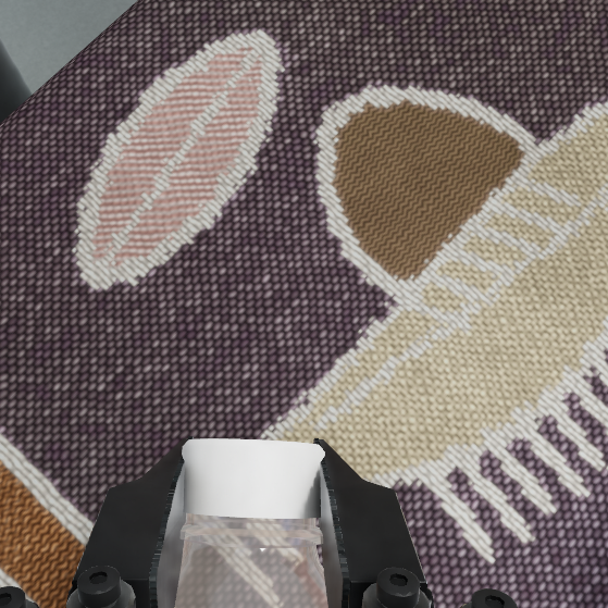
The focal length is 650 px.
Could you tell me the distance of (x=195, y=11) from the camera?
25.6 centimetres

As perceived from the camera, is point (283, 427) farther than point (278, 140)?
No

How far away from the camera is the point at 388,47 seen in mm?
258

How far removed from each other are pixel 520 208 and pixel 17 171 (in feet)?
0.60

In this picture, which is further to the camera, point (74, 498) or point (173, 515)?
point (74, 498)

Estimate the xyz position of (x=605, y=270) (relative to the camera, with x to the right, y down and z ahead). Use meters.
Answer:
(0.107, -0.012, 0.242)

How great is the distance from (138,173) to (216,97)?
0.137ft

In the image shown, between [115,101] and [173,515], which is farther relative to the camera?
[115,101]

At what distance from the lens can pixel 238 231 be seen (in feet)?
0.77

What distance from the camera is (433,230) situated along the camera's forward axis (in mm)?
241

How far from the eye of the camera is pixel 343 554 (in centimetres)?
10.7

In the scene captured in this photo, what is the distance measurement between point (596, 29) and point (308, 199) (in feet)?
0.43

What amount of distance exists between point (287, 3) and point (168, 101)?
6.2 centimetres

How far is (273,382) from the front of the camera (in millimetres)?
221

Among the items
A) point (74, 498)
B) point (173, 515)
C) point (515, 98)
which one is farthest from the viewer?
point (515, 98)

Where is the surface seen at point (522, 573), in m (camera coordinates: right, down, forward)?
(0.071, 0.087, 0.212)

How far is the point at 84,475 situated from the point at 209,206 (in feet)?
0.34

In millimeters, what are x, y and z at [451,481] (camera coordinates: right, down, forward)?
(49, 59, 218)

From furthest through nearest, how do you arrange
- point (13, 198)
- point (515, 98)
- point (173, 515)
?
point (515, 98), point (13, 198), point (173, 515)

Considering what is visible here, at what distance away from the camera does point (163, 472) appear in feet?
0.43

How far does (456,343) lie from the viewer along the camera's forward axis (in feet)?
0.76

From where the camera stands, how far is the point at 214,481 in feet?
0.43

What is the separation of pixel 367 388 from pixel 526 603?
85 mm
